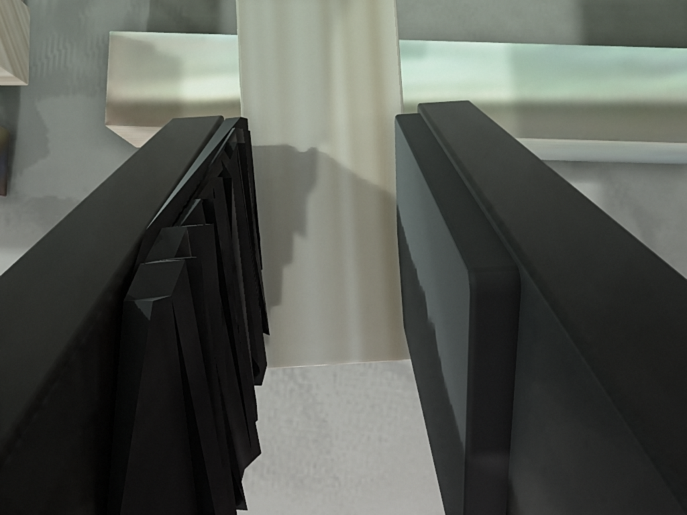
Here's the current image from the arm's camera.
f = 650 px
pixel (x=152, y=104) further than 300 millimetres from cam
=> no
Estimate the camera's range to pixel (x=93, y=208). Use a full sentence.
=> The distance from the camera to pixel (x=93, y=208) is 50 millimetres.
Next: depth of pixel (x=462, y=7) minus depth of pixel (x=434, y=99). Use a full sentence.
=> Subtracting the depth of pixel (x=434, y=99) from that of pixel (x=462, y=7) gives 26 millimetres.
is pixel (x=6, y=46) further away than 110 millimetres from cam
=> yes
What margin of depth does pixel (x=671, y=149) have over pixel (x=373, y=147)? Use a full sentence.
=> The additional distance from the camera to pixel (x=671, y=149), beyond pixel (x=373, y=147), is 79 millimetres.
Measure how far pixel (x=671, y=149) and pixel (x=6, y=46) are from each other. Use a full sentence.
=> Measured in 3D, the distance from pixel (x=671, y=149) to pixel (x=6, y=46) is 162 millimetres.
